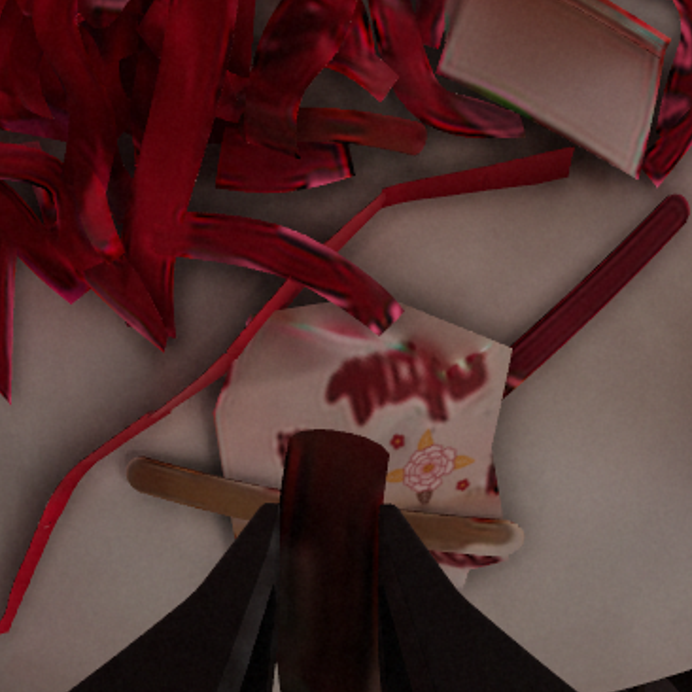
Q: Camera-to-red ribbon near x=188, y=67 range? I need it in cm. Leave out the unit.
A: 16.1
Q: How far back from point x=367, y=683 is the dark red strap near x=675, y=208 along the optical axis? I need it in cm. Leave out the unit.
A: 11.3
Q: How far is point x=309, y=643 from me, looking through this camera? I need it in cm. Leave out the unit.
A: 9.9
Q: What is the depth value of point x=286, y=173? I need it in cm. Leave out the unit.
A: 19.7
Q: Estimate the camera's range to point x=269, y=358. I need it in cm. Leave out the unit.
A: 20.4
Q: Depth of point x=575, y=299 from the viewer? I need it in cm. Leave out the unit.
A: 21.1
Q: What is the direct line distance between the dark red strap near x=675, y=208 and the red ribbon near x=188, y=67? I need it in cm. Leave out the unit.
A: 19.2
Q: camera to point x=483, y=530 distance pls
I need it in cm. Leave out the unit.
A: 20.2
